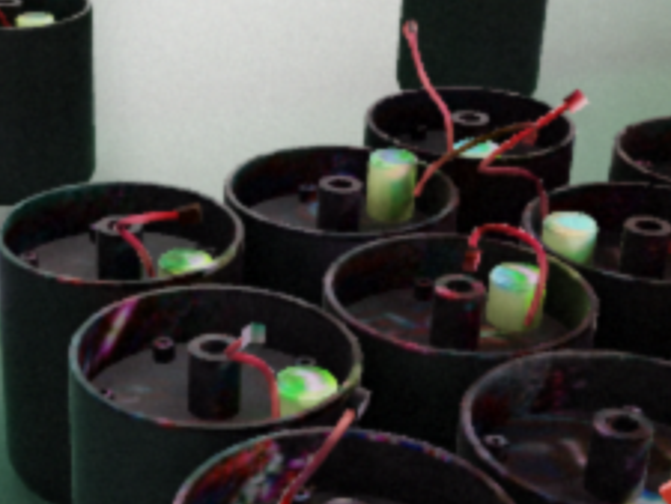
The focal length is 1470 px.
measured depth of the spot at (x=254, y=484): 34.1 centimeters
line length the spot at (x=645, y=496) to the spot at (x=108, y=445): 12.9 centimeters
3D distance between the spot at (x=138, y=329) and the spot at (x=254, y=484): 7.8 centimeters
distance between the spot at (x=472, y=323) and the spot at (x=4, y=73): 27.6 centimeters
